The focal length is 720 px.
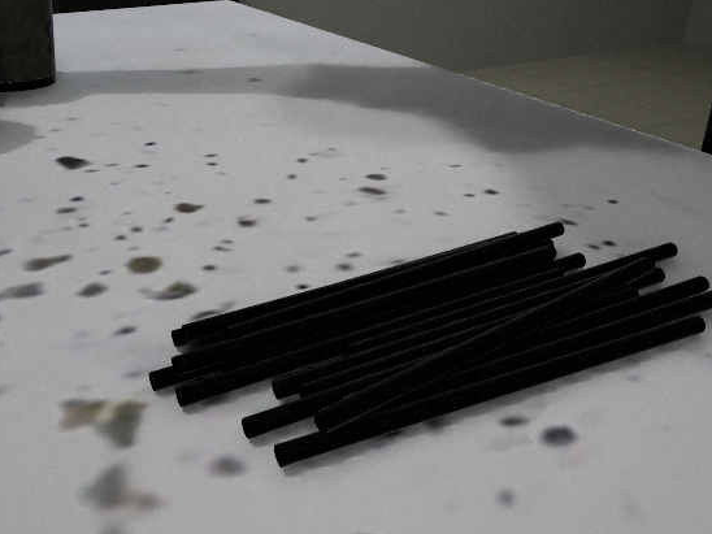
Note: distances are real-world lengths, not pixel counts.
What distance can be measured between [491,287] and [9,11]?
13.80 inches

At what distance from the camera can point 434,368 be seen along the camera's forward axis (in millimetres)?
167

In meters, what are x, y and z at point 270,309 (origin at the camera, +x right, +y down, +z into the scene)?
(-0.023, 0.012, 0.194)

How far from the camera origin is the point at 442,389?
16.7 centimetres

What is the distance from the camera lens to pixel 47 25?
43.7 centimetres

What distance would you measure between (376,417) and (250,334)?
0.041 metres

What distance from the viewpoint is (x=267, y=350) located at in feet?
0.588

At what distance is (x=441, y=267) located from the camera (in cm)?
21.3

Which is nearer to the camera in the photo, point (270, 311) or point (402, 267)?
point (270, 311)

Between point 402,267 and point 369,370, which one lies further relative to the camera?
point 402,267

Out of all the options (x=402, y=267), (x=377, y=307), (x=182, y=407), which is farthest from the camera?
(x=402, y=267)

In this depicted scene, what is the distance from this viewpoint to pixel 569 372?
0.177 m

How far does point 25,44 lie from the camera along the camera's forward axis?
16.77 inches

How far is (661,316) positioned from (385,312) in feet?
0.240

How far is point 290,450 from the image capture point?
14.7 centimetres

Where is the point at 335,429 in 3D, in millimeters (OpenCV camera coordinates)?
(-4, 34, 153)

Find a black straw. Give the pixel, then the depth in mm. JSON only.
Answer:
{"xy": [367, 305], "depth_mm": 192}

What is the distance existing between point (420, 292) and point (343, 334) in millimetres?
26
